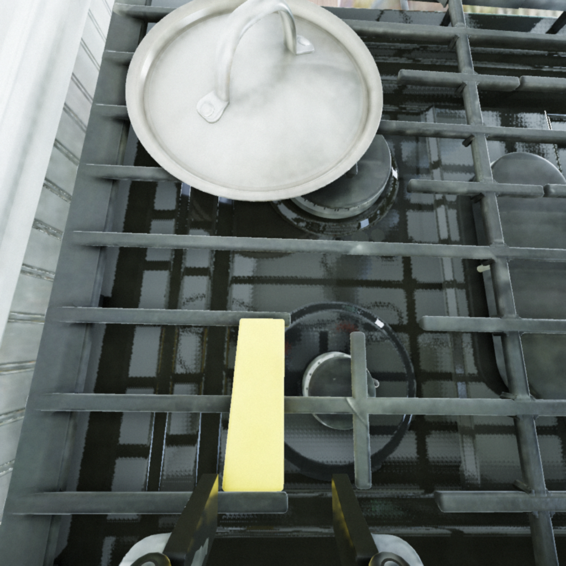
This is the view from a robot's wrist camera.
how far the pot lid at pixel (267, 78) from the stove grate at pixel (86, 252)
6.8 inches

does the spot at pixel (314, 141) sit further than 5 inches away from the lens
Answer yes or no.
Yes

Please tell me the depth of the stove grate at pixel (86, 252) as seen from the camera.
6.6 inches

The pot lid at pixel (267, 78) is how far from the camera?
7.0 inches

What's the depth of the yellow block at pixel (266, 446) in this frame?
4.6 inches

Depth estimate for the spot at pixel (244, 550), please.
6.8 inches

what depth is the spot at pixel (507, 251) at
7.0 inches

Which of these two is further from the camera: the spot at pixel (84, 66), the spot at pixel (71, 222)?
The spot at pixel (84, 66)

